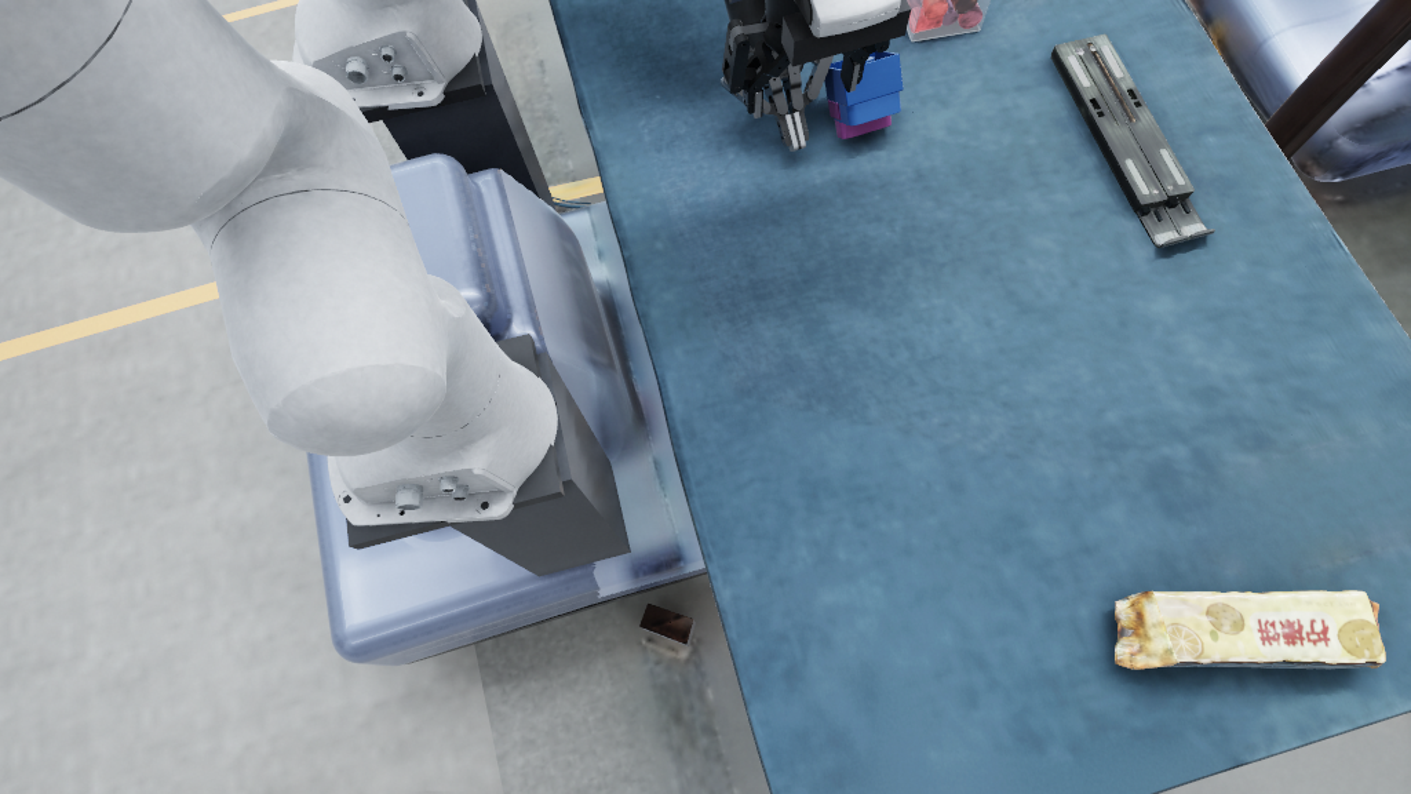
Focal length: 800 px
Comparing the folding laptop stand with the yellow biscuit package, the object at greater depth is the folding laptop stand.
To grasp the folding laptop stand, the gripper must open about 7 cm.
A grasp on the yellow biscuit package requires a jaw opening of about 6 cm.
